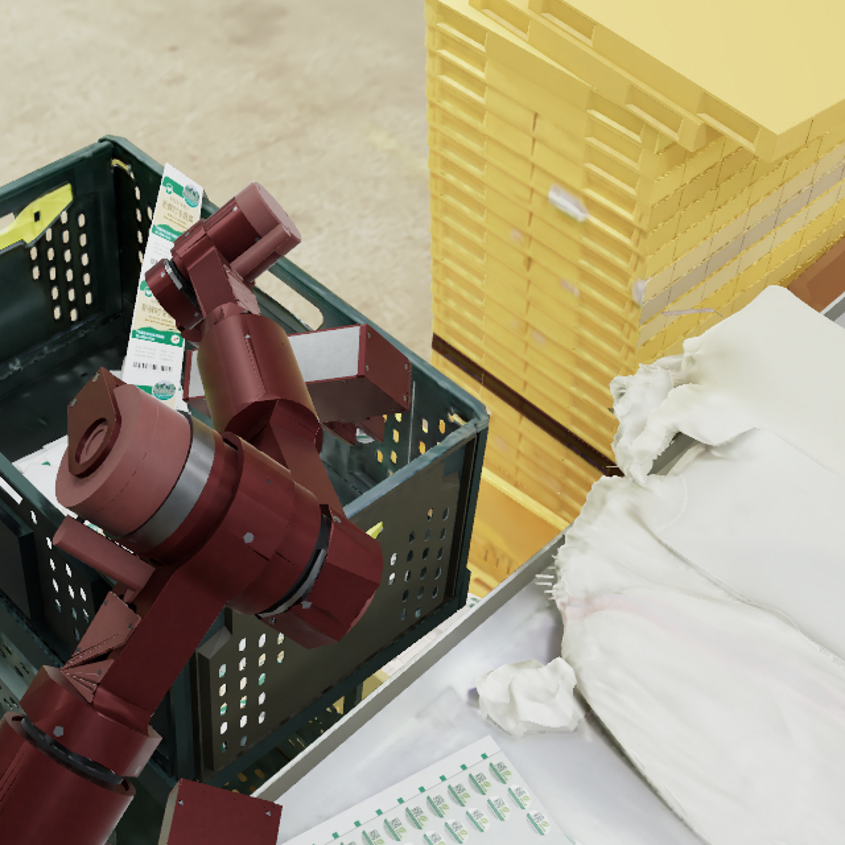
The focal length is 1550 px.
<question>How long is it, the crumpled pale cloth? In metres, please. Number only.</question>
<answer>0.09</answer>
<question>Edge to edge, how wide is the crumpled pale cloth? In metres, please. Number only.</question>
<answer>0.06</answer>
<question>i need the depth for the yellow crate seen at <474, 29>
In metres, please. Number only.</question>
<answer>1.99</answer>
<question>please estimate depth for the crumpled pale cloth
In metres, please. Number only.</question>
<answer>1.33</answer>
